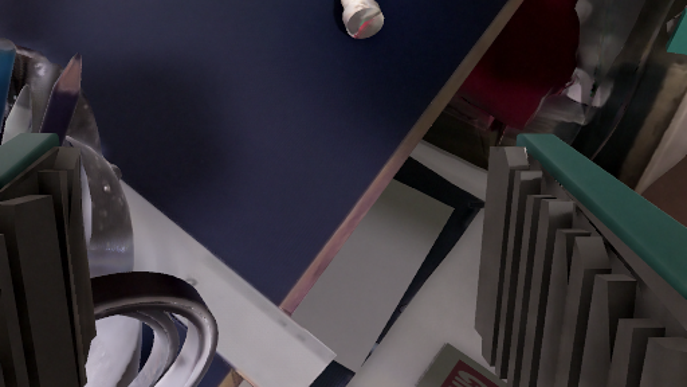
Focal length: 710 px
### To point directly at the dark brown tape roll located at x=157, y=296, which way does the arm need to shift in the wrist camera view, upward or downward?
down

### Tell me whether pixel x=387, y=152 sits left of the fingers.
no

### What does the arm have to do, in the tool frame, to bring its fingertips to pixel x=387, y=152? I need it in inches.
1.7 inches right; 2.9 inches down; 10.7 inches forward

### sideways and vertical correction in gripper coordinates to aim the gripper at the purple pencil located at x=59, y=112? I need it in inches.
2.5 inches left; 0.5 inches down

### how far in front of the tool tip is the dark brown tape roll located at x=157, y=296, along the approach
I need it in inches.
3.9 inches

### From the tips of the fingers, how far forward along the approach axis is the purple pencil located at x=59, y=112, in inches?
4.6 inches

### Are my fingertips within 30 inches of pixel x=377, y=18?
yes

